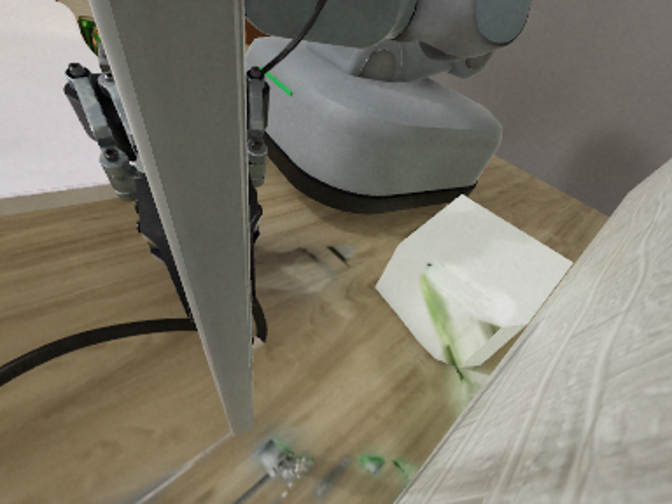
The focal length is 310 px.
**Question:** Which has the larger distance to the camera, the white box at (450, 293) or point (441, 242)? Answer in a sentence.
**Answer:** Between the white box at (450, 293) and point (441, 242), the more distant from the lens is point (441, 242).

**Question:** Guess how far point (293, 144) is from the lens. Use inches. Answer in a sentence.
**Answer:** Point (293, 144) is at a depth of 25.8 inches.

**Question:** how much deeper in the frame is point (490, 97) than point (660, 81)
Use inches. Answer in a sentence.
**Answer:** Measured from the camera, point (490, 97) sits behind point (660, 81) by 14.3 inches.

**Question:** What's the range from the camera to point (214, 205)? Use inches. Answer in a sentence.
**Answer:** Point (214, 205) has a depth from the camera of 2.8 inches.

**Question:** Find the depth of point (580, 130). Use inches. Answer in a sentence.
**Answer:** The picture puts point (580, 130) at a depth of 51.4 inches.

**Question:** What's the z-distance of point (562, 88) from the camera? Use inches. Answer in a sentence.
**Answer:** Along the camera's viewing axis, point (562, 88) is 51.4 inches out.

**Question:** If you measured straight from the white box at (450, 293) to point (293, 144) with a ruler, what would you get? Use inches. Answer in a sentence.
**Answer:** The 3D distance between the white box at (450, 293) and point (293, 144) comes to 16.9 inches.

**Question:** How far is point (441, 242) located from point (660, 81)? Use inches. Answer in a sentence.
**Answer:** Taking depth into account, point (441, 242) and point (660, 81) are 48.5 inches apart.

